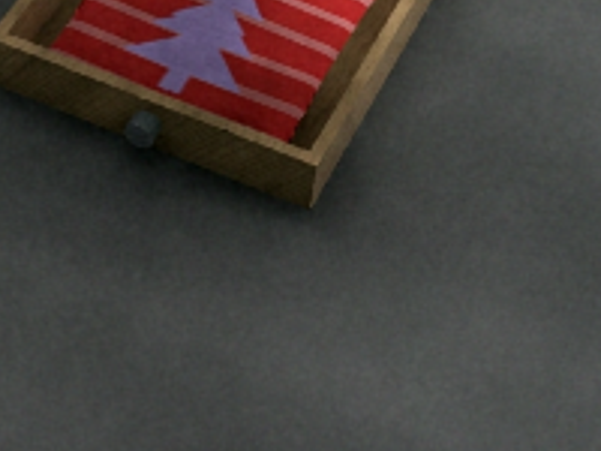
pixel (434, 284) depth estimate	122 centimetres
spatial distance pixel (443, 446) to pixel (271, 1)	32 centimetres
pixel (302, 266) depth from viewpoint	122 centimetres
